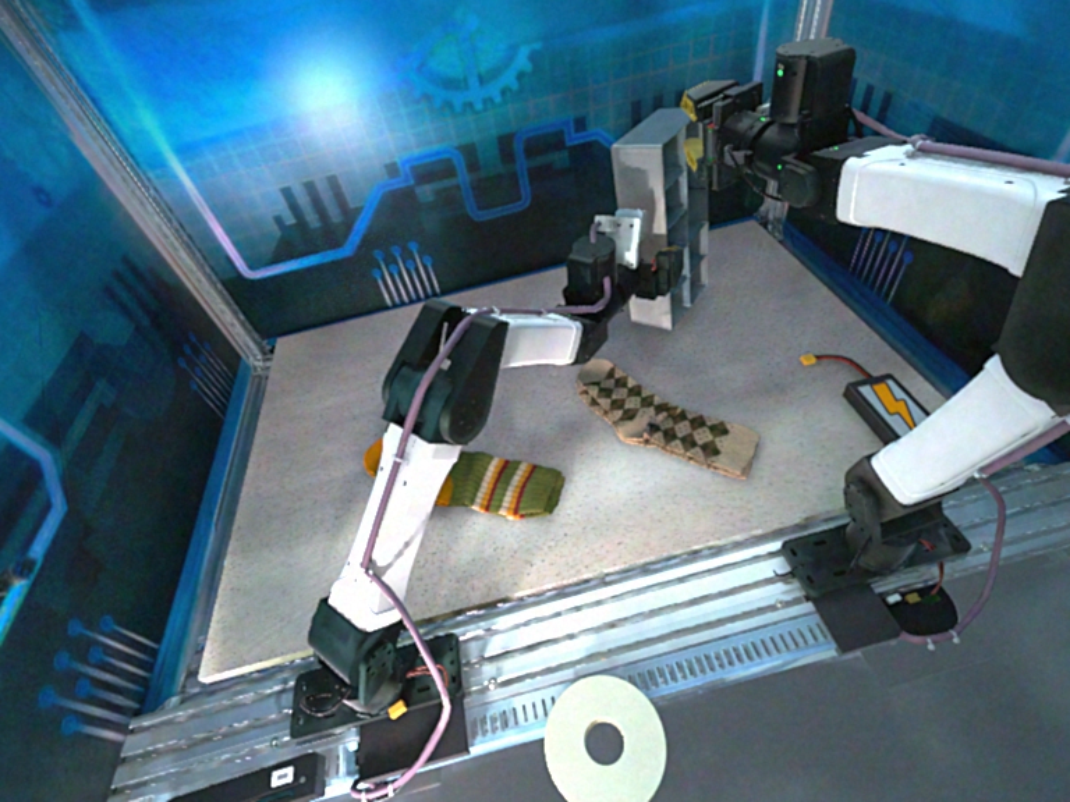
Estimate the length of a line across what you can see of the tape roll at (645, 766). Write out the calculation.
Actual size ≈ 12.3 cm
Edges: (545, 738), (665, 738)
Apparent size = 665 − 545 = 120 px
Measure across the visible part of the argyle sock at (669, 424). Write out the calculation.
Actual size ≈ 29.1 cm
Edges: (579, 382), (748, 462)
Apparent size = √((748 − 579)² + (462 − 382)²) = 187 px
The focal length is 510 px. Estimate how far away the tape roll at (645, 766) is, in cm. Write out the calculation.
Depth = focal length × actual size / apparent size = 510 × 12.3 / 120 = 52.3 cm
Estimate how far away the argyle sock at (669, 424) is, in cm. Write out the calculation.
Depth = focal length × actual size / apparent size = 510 × 29.1 / 187 = 79.4 cm
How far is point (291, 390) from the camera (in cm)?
100.7
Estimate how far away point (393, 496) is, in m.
0.488
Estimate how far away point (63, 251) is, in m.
0.709
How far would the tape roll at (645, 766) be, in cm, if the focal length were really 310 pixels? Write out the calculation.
Depth = focal length × actual size / apparent size = 310 × 12.3 / 120 = 31.8 cm
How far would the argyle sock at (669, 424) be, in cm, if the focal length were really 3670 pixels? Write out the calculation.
Depth = focal length × actual size / apparent size = 3670 × 29.1 / 187 = 571.1 cm
